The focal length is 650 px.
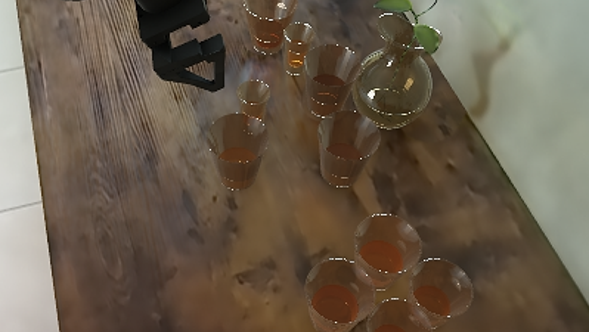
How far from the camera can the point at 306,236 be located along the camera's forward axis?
2.711ft

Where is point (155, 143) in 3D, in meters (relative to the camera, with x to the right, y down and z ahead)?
(-0.192, -0.030, 0.887)

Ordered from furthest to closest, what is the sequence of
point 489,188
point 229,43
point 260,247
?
point 229,43
point 489,188
point 260,247

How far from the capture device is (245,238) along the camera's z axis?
818 mm

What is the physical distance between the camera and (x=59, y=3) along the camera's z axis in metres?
1.028

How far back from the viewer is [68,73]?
947 mm

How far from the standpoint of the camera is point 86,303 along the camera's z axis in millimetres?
752

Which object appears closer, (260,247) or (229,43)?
(260,247)

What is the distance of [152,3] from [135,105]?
1.215 ft

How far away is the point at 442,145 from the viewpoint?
0.924 meters

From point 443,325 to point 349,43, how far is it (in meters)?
0.455

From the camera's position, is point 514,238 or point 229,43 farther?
point 229,43

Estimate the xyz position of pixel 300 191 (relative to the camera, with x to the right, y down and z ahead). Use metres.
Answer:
(0.007, 0.033, 0.863)

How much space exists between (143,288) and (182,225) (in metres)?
0.095

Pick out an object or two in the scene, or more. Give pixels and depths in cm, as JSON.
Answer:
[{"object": "plain tea glass", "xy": [236, 139], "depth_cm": 85.3}]

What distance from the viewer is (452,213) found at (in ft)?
2.832

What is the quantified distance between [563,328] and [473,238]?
14.0cm

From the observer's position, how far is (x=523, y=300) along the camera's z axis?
0.804 metres
